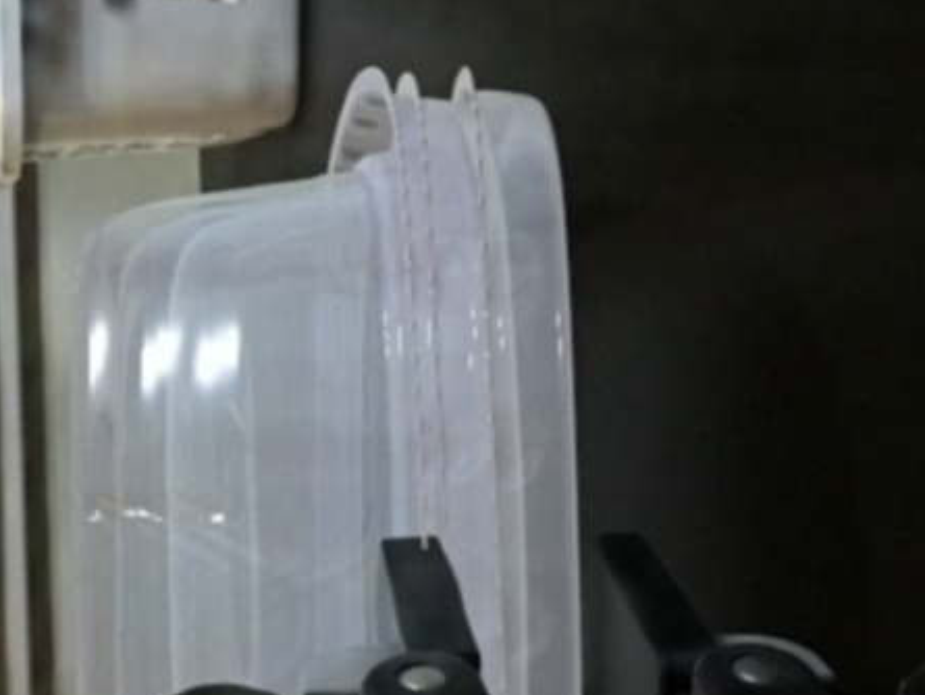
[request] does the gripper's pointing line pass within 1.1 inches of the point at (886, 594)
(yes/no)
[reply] No
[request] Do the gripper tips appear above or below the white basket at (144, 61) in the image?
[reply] Below
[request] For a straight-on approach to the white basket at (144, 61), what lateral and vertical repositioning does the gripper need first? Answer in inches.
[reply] Left 3.0 inches, up 2.4 inches
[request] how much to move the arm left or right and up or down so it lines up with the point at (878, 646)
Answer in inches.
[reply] Right 2.5 inches, down 0.7 inches
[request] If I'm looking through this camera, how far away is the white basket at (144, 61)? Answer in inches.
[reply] About 18.6 inches
